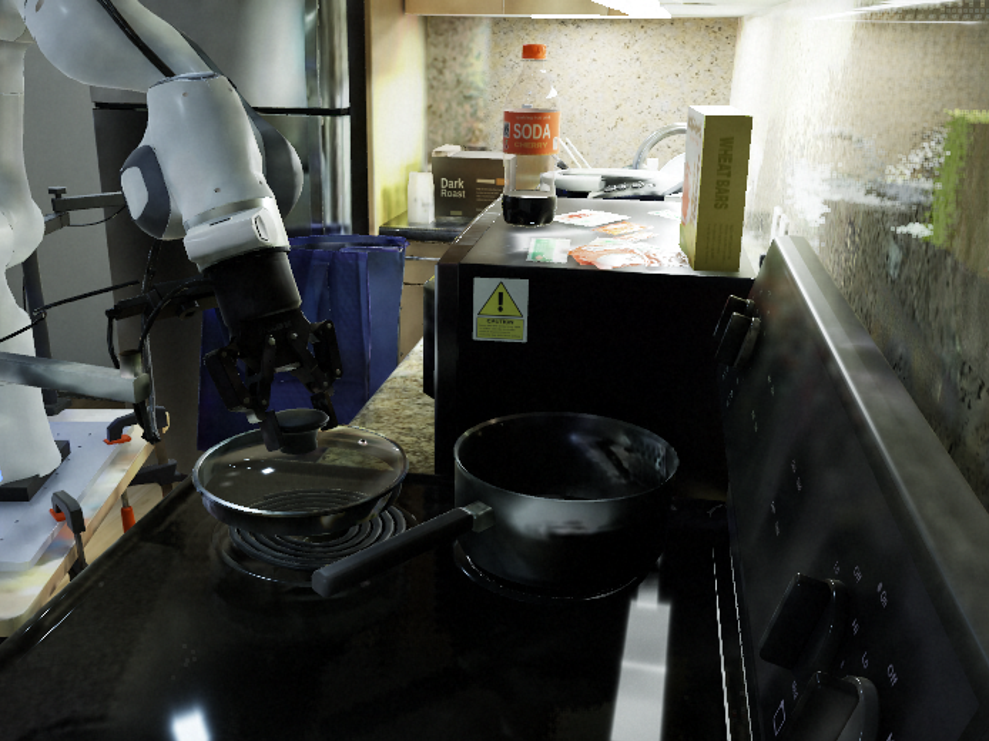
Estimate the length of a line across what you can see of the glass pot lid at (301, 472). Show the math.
Real size ≈ 20.2 cm
Opposite edges: (192, 472), (407, 472)
Apparent size = 407 - 192 = 215 px
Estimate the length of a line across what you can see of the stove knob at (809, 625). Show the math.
Real size ≈ 4.5 cm
Opposite edges: (788, 669), (833, 580)
Apparent size = sqrt((833 - 788)^2 + (669 - 580)^2) = 100 px
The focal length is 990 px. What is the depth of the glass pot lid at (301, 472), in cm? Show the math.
Distance = focal length * real size / apparent size = 990 * 20.2 / 215 = 93.0 cm
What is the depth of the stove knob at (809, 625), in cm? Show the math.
Distance = focal length * real size / apparent size = 990 * 4.5 / 100 = 44.5 cm
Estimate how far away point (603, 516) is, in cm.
81.9
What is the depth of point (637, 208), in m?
1.396
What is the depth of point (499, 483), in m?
1.005
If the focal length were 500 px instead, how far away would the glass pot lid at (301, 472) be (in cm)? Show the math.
Distance = focal length * real size / apparent size = 500 * 20.2 / 215 = 47.0 cm
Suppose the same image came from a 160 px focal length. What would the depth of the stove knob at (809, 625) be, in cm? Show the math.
Distance = focal length * real size / apparent size = 160 * 4.5 / 100 = 7.2 cm
